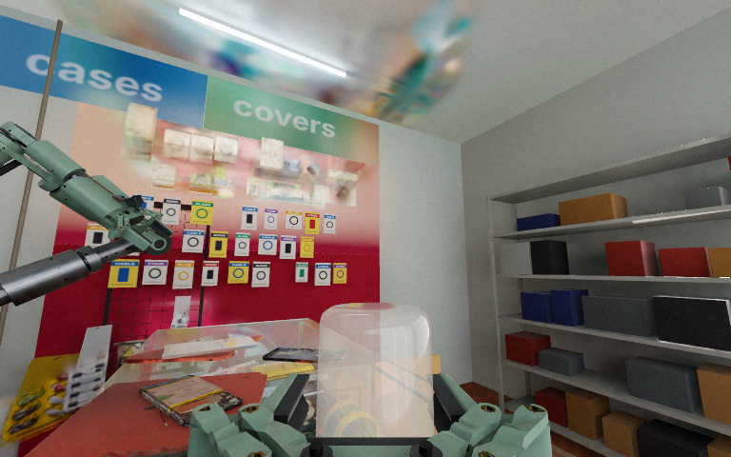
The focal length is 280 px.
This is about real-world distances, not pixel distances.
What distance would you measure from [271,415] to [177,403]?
351 millimetres

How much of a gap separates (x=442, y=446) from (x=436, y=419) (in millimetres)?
68

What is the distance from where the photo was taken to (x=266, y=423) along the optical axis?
0.110m

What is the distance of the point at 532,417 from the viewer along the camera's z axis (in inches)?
4.44

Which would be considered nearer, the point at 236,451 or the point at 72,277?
the point at 236,451

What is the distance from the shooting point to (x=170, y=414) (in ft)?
1.095

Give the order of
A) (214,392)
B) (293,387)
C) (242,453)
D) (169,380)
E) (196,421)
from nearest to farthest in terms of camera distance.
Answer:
(242,453) → (196,421) → (293,387) → (214,392) → (169,380)

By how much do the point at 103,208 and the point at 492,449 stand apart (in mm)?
784

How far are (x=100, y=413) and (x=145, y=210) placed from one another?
478 mm

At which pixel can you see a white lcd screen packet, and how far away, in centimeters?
(167,352), 54.4 centimeters

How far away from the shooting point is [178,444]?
28.4 cm

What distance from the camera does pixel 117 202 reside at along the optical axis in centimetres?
61.6

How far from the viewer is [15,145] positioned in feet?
1.826

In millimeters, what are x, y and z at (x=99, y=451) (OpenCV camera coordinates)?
(-261, 219, 271)

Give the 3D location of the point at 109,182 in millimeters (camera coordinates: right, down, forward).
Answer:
(-595, -108, 643)

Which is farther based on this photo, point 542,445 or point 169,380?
point 169,380

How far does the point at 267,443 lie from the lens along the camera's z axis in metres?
0.099

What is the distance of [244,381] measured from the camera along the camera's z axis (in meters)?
0.445
